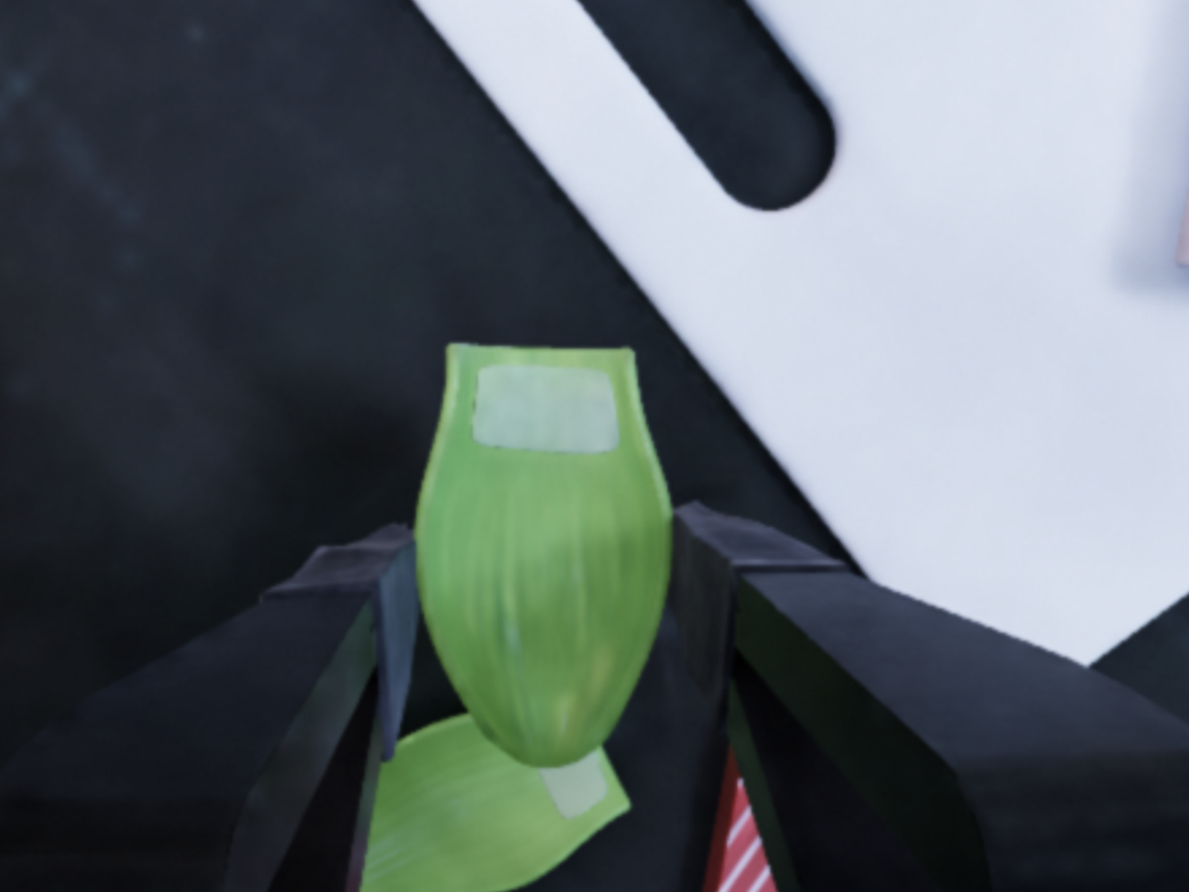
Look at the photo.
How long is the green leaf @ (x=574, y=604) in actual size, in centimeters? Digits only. 5.6
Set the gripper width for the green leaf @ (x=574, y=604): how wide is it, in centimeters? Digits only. 3.3
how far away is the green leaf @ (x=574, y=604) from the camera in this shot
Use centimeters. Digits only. 15.0
